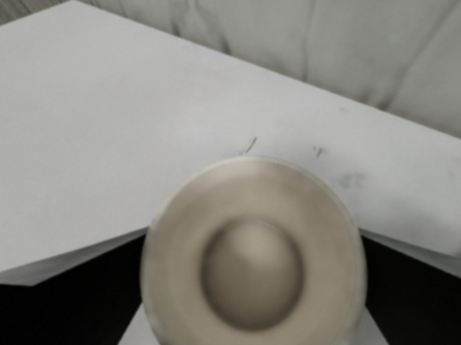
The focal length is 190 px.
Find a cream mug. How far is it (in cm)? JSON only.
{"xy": [279, 316], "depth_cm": 11.0}
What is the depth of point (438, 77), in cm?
17.6
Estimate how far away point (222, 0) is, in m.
0.231
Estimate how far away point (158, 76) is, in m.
0.251
